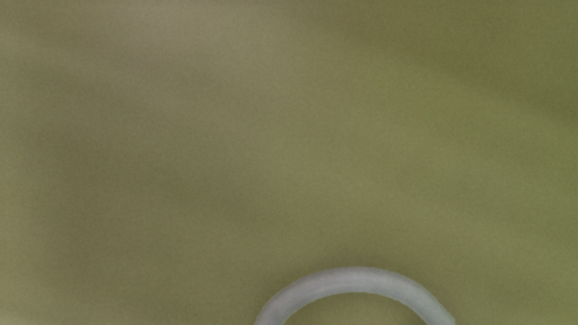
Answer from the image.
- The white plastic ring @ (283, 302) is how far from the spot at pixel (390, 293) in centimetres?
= 1.9
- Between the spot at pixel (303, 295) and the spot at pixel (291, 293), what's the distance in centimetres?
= 0.2
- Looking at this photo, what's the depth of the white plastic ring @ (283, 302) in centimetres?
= 11.2
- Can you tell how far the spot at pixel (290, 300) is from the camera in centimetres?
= 11.1
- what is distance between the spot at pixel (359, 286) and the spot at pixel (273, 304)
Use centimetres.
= 1.6
